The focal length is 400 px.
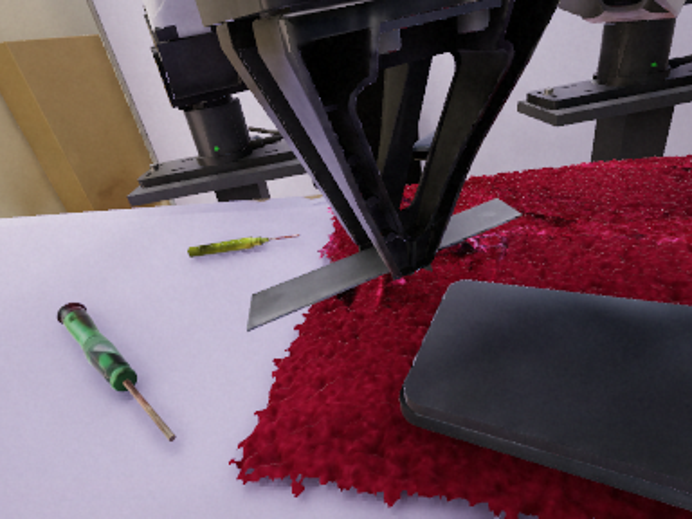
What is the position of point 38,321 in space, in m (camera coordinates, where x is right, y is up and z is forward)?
(-0.195, -0.039, 0.248)

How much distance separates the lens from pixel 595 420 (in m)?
0.112

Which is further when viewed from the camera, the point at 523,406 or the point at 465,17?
the point at 523,406

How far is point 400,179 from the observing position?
0.428 feet

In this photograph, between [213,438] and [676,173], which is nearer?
[213,438]

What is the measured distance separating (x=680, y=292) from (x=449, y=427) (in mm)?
123

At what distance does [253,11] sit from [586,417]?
0.129m

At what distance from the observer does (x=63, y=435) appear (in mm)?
164

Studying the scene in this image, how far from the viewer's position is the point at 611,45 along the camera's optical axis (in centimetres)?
42.2

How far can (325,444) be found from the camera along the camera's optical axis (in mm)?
135

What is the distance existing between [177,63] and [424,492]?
391 millimetres

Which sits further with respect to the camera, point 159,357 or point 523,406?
point 159,357

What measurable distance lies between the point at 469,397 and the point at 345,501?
0.050 m

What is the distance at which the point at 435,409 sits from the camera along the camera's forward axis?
0.408 feet

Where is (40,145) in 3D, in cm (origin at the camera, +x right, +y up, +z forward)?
(-107.3, 40.2, 137.8)

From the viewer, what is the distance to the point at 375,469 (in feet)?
0.414

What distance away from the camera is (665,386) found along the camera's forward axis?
0.118 meters

